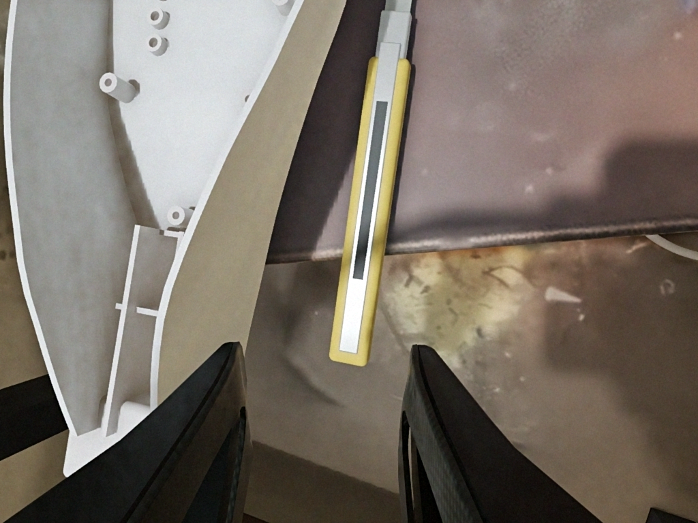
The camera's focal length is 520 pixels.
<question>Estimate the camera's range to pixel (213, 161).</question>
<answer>0.161 meters</answer>
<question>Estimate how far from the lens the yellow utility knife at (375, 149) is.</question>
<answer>0.161 meters</answer>
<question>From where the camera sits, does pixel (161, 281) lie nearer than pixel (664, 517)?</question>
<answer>yes</answer>
